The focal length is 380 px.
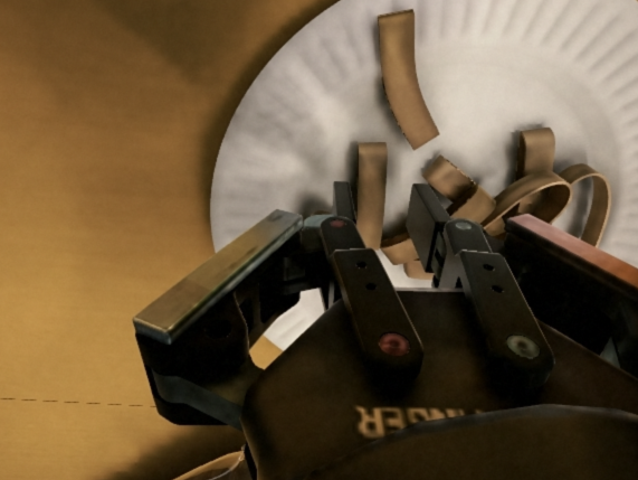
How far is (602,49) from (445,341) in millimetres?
142

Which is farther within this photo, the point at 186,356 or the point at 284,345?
the point at 284,345

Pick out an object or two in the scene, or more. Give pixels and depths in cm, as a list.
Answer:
- brown strip [405,111]: 16.1 cm
- rubber bands [597,229]: 18.7 cm

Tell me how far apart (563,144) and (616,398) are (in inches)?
5.63

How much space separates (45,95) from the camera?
16.7 cm

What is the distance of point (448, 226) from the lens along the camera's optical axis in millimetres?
125

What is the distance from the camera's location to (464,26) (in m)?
0.144

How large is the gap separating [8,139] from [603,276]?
24.0 centimetres

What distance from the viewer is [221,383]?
0.264 ft

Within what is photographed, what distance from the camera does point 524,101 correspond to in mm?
168

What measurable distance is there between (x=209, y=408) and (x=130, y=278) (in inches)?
6.39

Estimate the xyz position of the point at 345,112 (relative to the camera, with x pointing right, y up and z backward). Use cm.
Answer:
(1.2, 5.7, -16.8)

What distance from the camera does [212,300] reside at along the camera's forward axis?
8.8 centimetres

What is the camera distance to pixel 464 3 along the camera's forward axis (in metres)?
0.139

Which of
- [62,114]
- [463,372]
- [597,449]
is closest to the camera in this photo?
[597,449]

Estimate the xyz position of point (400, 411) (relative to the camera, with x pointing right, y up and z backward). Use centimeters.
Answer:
(1.5, -3.1, -6.9)

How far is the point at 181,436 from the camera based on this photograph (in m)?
0.301

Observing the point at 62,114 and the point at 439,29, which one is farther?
the point at 62,114
